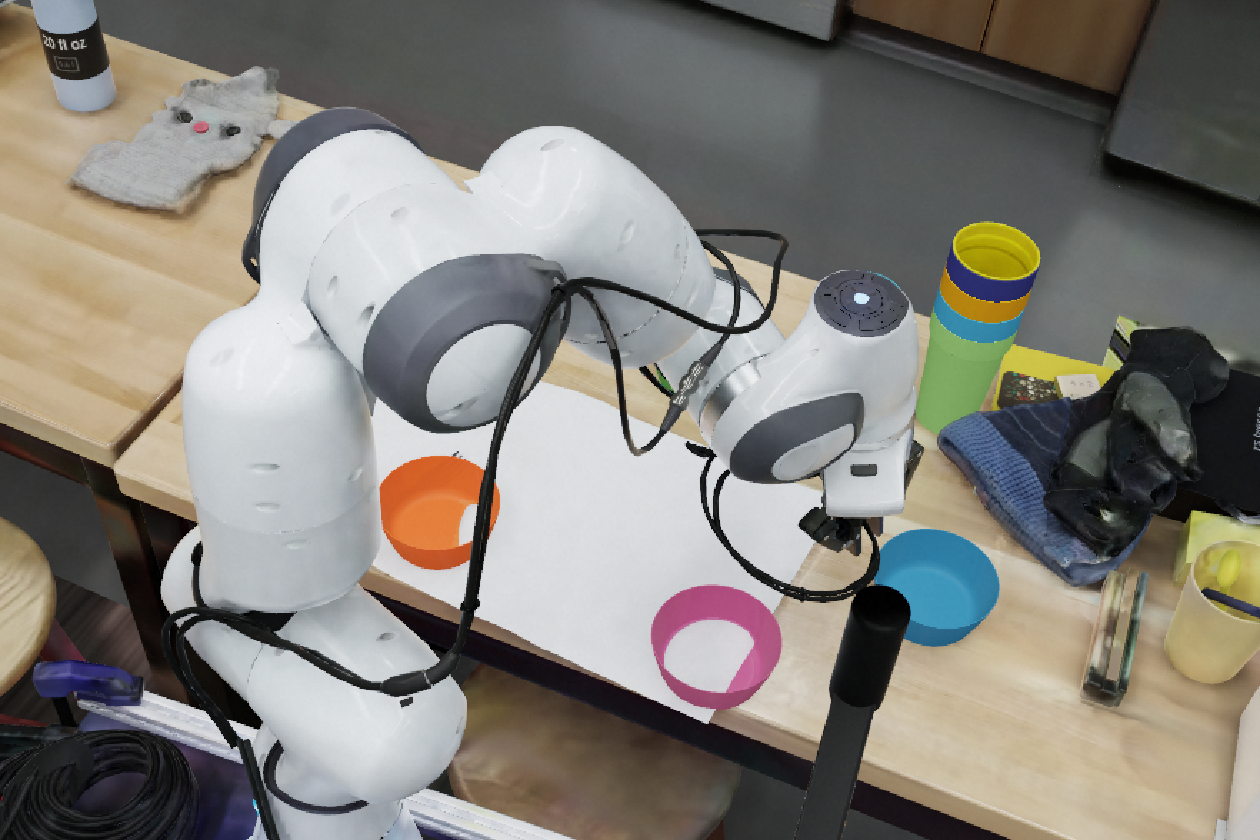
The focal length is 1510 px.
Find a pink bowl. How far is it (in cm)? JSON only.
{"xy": [743, 605], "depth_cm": 141.5}
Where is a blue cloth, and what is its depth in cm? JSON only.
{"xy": [1006, 443], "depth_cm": 158.1}
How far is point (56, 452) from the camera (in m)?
1.622
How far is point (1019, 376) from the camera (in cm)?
167.9
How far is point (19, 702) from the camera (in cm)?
247.2
